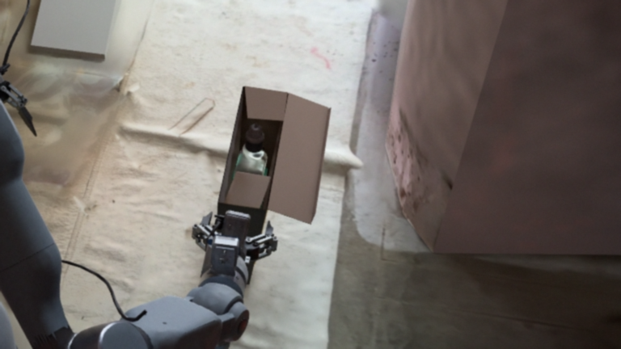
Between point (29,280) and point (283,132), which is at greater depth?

point (283,132)

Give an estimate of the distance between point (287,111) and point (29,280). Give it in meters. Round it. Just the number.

0.8

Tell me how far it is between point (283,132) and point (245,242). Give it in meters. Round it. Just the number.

0.3

